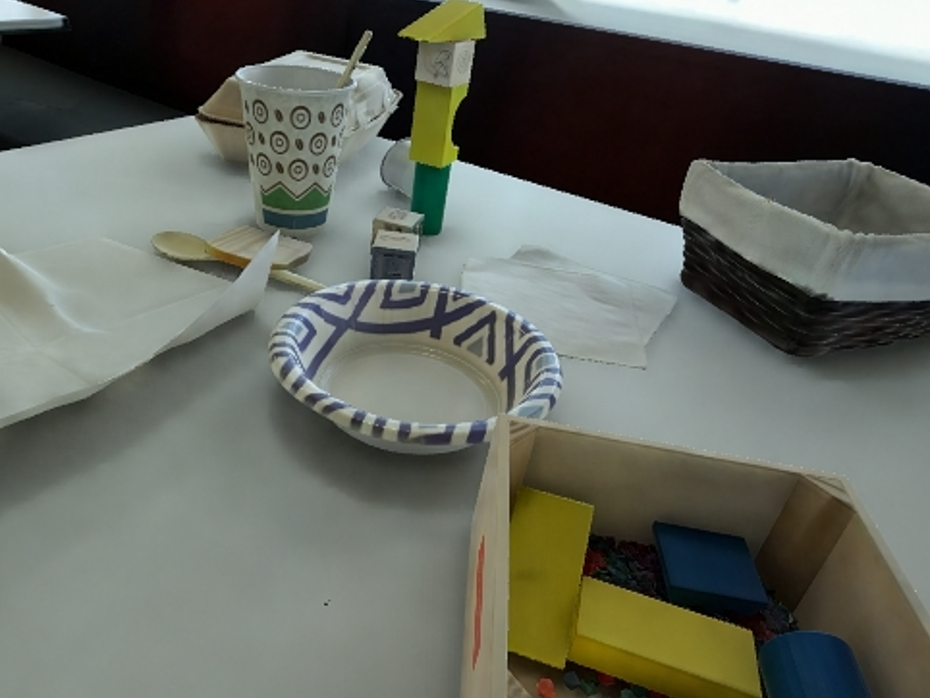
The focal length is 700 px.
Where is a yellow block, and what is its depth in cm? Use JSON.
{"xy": [680, 643], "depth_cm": 23.9}
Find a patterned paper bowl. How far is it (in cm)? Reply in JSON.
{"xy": [410, 367], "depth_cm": 40.9}
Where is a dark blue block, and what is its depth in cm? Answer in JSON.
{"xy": [709, 560], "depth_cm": 27.0}
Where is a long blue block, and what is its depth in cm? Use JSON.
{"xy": [817, 683], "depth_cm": 21.7}
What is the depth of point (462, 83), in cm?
51.4
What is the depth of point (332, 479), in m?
0.326
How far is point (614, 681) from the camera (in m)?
0.247
